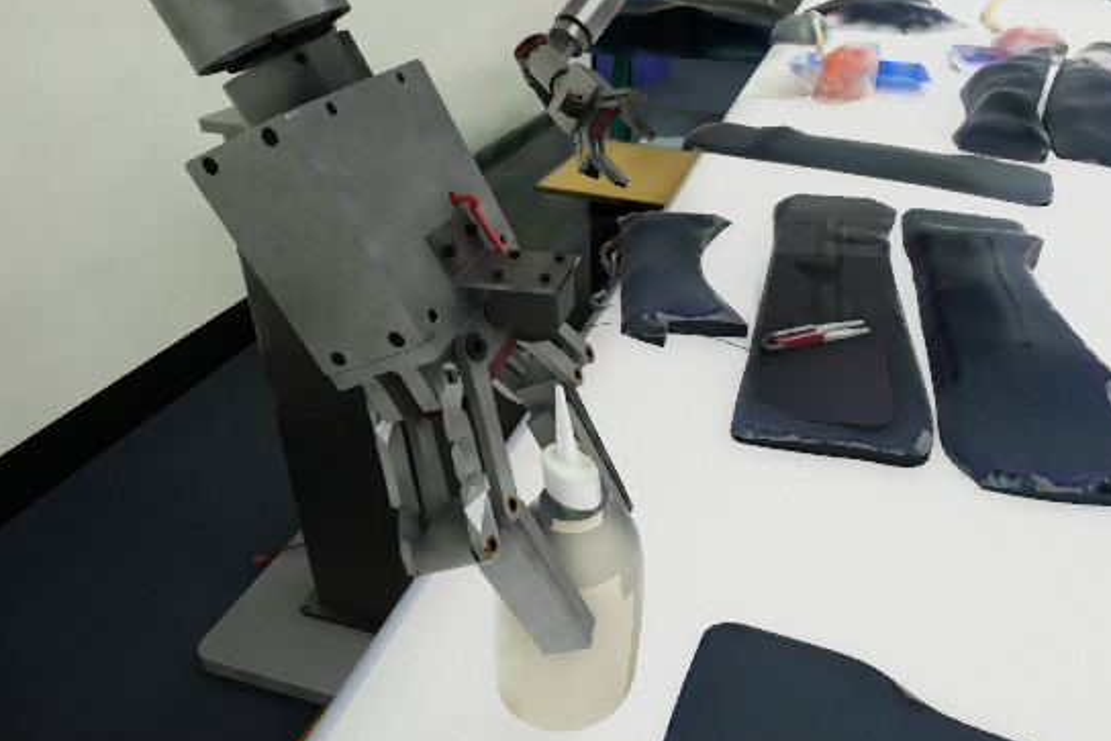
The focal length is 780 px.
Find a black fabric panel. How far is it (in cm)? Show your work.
Location: (811, 241)
Endpoints: (772, 266), (882, 266)
Size in pixels = 882 - 772 = 110 px
Real size ≈ 11.5 cm
Distance from the camera = focal length · real size / size in pixels = 780 · 11.5 / 110 = 81.5 cm
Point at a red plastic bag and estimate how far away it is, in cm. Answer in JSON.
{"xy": [838, 68], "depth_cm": 160.3}
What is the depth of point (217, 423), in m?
1.784
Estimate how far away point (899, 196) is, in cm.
115.7
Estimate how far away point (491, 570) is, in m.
0.273
